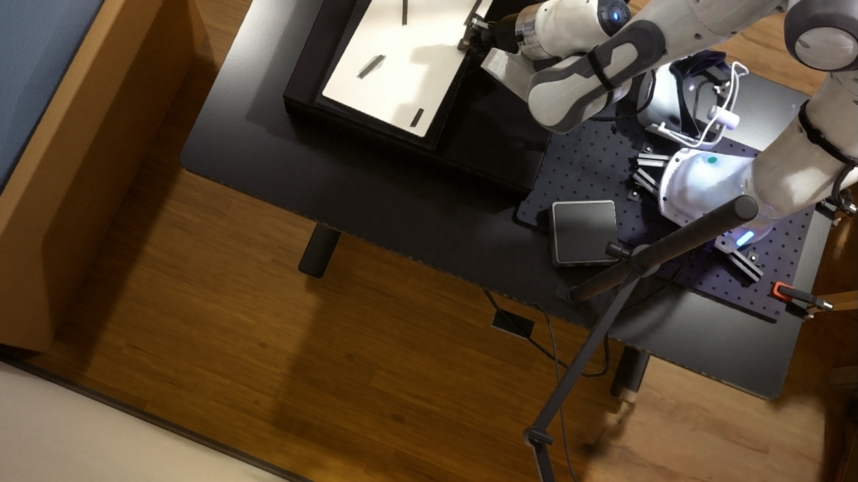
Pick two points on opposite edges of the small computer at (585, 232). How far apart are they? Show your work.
Actual size: about 12.2 cm
Edge pixels: (550, 234), (617, 231)
Apparent size = sqrt((617 - 550)^2 + (234 - 231)^2) = 67 px
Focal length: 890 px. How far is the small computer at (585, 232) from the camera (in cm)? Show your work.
Depth = focal length * actual size / apparent size = 890 * 12.2 / 67 = 162.1 cm
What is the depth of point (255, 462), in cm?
223.3
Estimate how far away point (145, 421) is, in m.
2.15
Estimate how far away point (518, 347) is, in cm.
236.9
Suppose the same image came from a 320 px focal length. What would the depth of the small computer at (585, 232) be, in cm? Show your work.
Depth = focal length * actual size / apparent size = 320 * 12.2 / 67 = 58.3 cm
